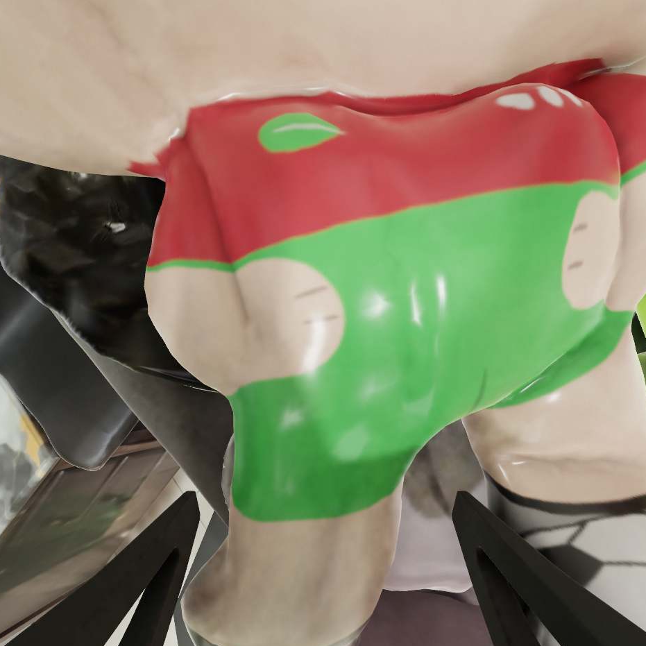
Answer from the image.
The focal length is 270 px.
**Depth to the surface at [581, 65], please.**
0.08 m

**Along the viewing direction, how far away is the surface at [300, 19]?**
0.06 m

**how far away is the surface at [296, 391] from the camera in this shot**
0.07 m

